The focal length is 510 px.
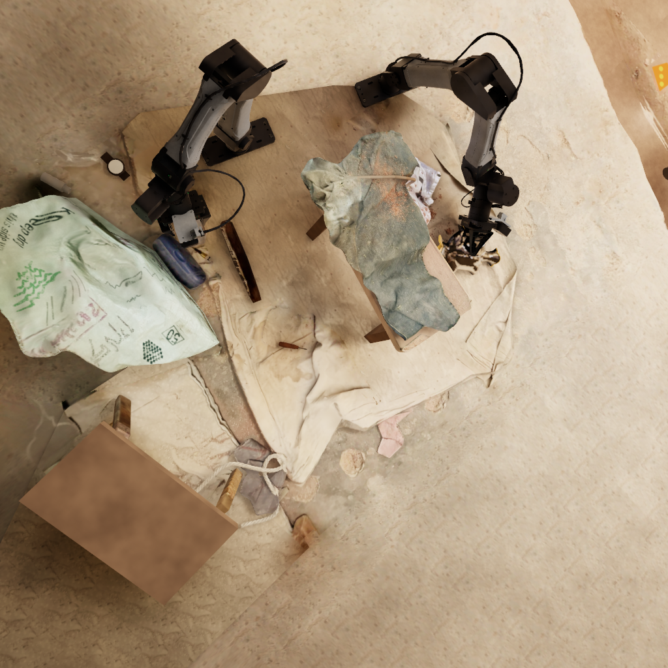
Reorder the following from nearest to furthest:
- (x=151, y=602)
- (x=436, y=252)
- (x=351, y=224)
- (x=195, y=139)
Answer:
(x=195, y=139)
(x=351, y=224)
(x=436, y=252)
(x=151, y=602)

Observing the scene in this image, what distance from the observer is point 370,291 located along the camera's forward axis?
1.22 m

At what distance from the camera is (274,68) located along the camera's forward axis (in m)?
1.06

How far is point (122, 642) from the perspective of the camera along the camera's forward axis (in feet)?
4.41

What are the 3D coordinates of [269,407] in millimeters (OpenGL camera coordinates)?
(-177, -200, -1403)

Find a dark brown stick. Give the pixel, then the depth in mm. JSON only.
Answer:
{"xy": [245, 273], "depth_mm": 1359}

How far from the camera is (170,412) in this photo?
4.464ft

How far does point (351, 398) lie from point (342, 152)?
689 millimetres

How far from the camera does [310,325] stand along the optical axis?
4.667 ft

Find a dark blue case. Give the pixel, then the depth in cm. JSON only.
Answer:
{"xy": [176, 255], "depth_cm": 132.5}

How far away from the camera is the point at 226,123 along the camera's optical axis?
1.19 m

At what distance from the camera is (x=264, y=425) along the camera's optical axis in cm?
140.0

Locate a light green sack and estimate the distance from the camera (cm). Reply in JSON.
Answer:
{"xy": [46, 262], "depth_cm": 121.0}

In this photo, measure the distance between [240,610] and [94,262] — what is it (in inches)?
39.03

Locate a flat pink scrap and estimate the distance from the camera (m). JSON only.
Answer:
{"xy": [391, 438], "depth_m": 1.480}

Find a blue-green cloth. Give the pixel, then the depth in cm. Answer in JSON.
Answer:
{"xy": [355, 207], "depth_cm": 116.6}

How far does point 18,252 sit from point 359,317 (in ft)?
2.81

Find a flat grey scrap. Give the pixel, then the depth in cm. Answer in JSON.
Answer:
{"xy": [253, 483], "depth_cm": 138.6}

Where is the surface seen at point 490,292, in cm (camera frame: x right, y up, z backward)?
(46.8, 12.4, -153.5)

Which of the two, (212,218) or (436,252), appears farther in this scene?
(212,218)

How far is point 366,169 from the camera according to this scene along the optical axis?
118.2 centimetres

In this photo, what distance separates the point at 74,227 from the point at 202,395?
1.700 feet

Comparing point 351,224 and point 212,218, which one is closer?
point 351,224
